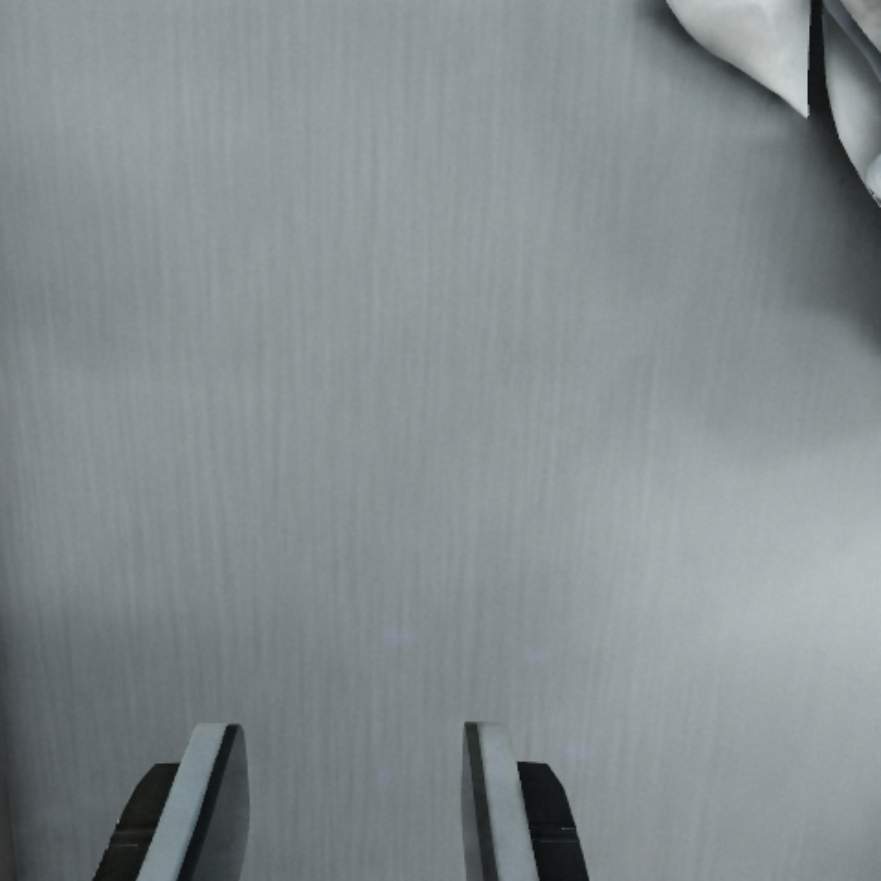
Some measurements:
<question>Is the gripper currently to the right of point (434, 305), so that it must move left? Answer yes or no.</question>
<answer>no</answer>
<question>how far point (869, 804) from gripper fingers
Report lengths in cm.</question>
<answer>19.8 cm</answer>
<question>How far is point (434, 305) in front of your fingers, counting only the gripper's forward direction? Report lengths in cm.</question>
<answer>11.0 cm</answer>
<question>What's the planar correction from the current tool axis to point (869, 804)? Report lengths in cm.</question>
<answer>right 14.8 cm, then down 9.3 cm</answer>
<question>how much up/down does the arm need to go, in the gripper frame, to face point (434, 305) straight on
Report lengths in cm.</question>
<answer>up 5.5 cm</answer>
